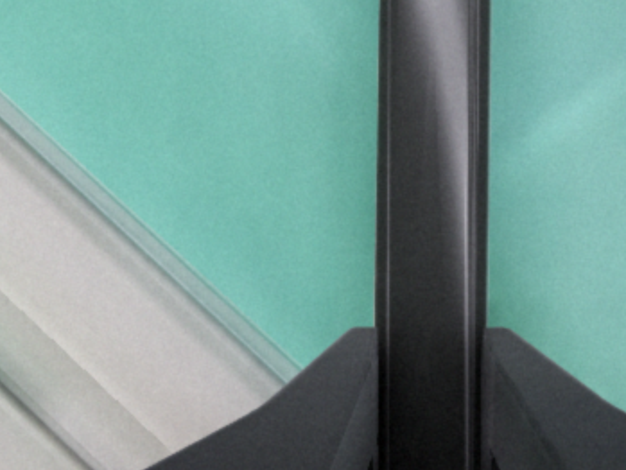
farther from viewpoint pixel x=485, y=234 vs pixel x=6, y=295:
pixel x=6, y=295
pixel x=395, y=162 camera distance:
0.120 meters
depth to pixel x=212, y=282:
0.165 meters
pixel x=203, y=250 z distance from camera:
0.166 meters
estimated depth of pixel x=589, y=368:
0.161 meters
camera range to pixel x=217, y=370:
0.148 meters
